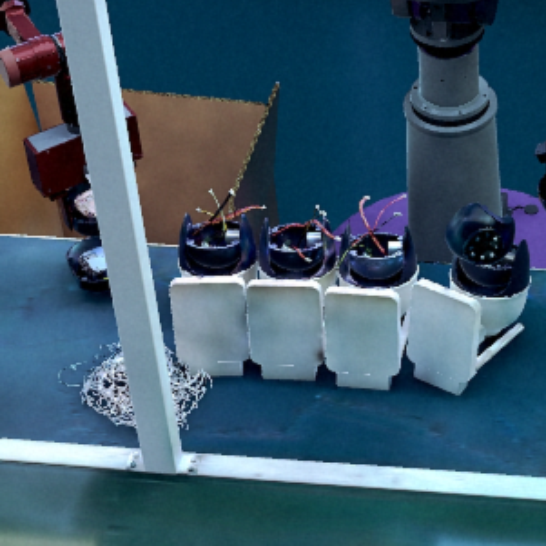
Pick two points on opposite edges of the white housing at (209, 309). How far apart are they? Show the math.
Actual size ≈ 24.7 cm
Edge pixels: (204, 371), (220, 207)
Size in pixels = sqrt((220 - 204)^2 + (371 - 207)^2) = 165 px
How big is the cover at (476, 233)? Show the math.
Actual size ≈ 9.8 cm
Edge pixels: (449, 222), (511, 248)
Size in pixels = sqrt((511 - 449)^2 + (248 - 222)^2) = 67 px
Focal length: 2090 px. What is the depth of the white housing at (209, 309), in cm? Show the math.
Depth = focal length * actual size / size in pixels = 2090 * 24.7 / 165 = 312.9 cm
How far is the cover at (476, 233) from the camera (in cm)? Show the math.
Depth = focal length * actual size / size in pixels = 2090 * 9.8 / 67 = 305.7 cm
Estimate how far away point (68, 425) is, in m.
3.03
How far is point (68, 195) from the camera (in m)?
3.15
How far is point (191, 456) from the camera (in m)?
2.97
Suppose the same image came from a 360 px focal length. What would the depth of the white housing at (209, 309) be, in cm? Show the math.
Depth = focal length * actual size / size in pixels = 360 * 24.7 / 165 = 53.9 cm
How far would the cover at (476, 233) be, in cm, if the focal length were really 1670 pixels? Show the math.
Depth = focal length * actual size / size in pixels = 1670 * 9.8 / 67 = 244.3 cm
